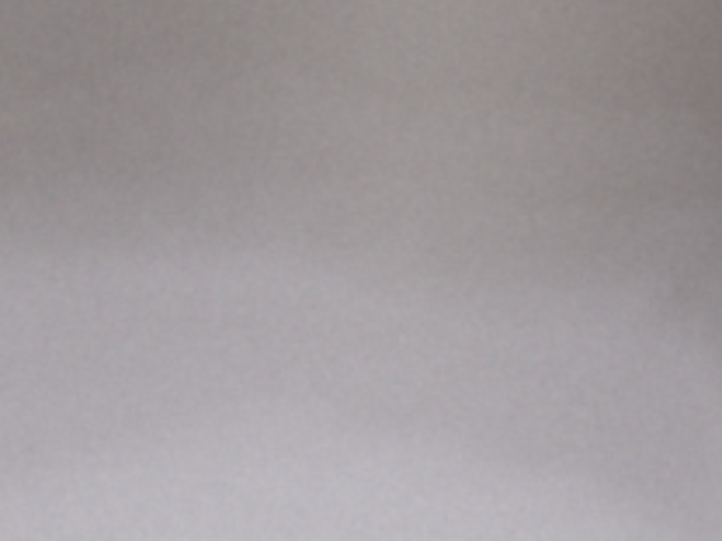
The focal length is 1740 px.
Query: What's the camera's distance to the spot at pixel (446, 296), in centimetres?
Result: 10.2
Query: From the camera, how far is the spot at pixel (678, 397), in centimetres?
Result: 10.3
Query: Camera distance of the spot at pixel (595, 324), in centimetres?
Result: 10.2
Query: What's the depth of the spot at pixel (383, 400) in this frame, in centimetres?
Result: 10.7
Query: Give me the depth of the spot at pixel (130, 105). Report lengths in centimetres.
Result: 9.0
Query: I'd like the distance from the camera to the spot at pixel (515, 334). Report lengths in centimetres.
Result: 10.4
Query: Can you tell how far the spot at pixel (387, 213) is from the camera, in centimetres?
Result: 9.7
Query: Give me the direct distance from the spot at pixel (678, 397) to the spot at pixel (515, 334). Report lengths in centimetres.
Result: 1.0
